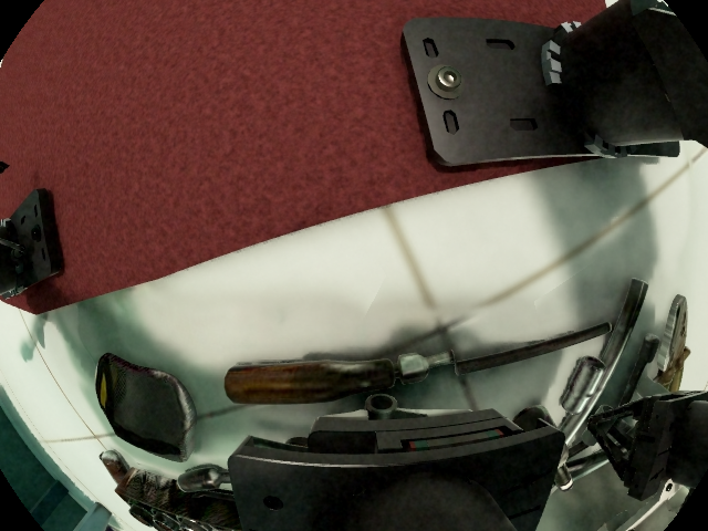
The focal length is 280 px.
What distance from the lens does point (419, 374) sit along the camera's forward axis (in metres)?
0.133

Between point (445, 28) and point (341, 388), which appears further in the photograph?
point (341, 388)

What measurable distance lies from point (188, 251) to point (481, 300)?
15.8 cm

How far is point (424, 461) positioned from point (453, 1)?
0.192 metres

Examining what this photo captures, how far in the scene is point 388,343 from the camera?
0.146 meters

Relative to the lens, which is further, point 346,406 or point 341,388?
point 346,406

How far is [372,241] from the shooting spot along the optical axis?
133mm

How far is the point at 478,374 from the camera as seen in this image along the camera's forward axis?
150 millimetres

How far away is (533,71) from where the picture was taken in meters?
0.088

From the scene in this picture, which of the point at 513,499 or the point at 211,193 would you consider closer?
the point at 513,499

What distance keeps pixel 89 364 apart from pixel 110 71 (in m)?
0.247

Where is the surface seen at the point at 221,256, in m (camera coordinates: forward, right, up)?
(0.138, -0.070, 0.005)

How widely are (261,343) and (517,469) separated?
5.39 inches

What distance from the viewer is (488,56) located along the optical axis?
89 millimetres

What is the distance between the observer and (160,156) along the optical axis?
0.386 feet

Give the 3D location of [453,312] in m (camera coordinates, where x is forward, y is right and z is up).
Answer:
(0.141, 0.052, -0.025)

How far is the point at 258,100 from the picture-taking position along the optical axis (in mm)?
111
